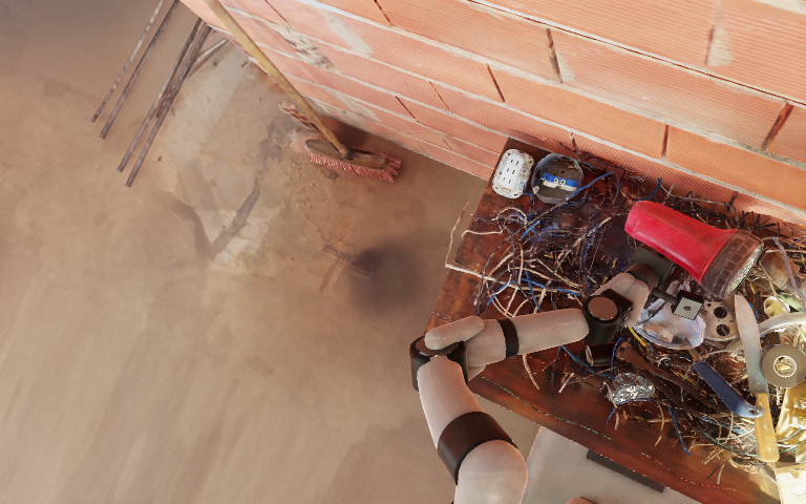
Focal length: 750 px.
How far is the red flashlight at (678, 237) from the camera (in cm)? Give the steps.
Actual size ≈ 22.7 cm
Edge pixels: (629, 213), (749, 272)
Apparent size = √((749 − 629)² + (272 − 213)²) = 134 px
Distance = focal length × actual size ÷ apparent size = 750 × 22.7 ÷ 134 = 127.1 cm
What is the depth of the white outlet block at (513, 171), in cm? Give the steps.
Actual size ≈ 9.7 cm
Edge pixels: (504, 196), (521, 151)
Apparent size = √((521 − 504)² + (196 − 151)²) = 48 px
Distance = focal length × actual size ÷ apparent size = 750 × 9.7 ÷ 48 = 151.6 cm
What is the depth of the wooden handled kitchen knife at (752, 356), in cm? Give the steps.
Actual size ≈ 27.7 cm
Edge pixels: (744, 299), (769, 461)
Apparent size = √((769 − 744)² + (461 − 299)²) = 164 px
Distance = focal length × actual size ÷ apparent size = 750 × 27.7 ÷ 164 = 126.7 cm
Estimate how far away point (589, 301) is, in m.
1.212
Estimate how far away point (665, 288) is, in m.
1.400
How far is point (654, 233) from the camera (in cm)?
132.8
